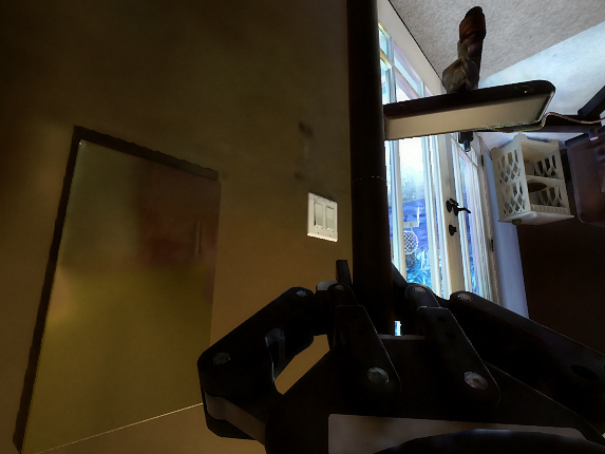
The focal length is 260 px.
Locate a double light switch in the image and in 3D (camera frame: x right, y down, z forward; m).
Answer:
(310, 231), at (0.025, 0.019, 0.655)

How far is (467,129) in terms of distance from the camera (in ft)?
0.970

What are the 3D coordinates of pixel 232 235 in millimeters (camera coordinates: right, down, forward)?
(-135, 23, 512)

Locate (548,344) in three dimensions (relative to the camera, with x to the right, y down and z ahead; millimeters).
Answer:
(83, 40, 82)

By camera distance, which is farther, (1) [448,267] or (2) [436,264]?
(1) [448,267]

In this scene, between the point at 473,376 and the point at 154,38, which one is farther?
the point at 154,38

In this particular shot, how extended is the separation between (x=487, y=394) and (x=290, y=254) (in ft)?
1.804

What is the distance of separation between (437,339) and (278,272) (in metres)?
0.505

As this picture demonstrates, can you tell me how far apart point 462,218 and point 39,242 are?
190.6 centimetres

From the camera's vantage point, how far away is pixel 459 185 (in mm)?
1705

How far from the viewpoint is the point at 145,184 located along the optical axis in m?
0.414

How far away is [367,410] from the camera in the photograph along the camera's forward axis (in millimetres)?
63

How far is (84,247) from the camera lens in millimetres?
350

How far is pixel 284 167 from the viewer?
25.15 inches

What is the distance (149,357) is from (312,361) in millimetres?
355

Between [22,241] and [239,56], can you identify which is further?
[239,56]

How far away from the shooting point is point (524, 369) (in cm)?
9.5

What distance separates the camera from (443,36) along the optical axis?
1.453 meters
